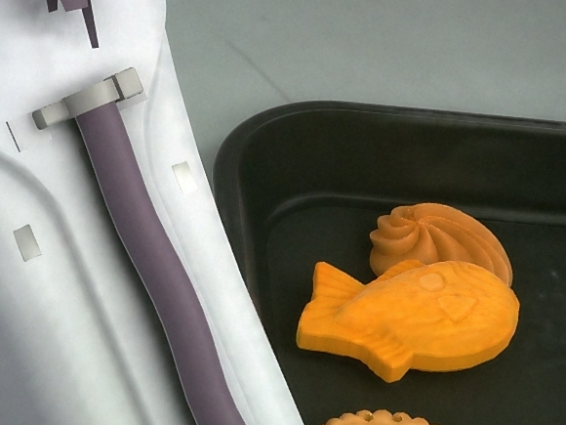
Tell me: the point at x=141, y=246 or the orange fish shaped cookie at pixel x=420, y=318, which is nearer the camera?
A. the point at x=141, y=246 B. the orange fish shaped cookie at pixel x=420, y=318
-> A
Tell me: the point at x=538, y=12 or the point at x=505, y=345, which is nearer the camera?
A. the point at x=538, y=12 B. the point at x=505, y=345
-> B
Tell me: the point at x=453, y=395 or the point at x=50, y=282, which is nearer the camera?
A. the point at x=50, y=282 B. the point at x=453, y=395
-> A
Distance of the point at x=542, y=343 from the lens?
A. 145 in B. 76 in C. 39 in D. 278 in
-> C
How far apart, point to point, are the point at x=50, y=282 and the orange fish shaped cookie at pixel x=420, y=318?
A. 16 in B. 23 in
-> A
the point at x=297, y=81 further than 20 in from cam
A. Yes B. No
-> A
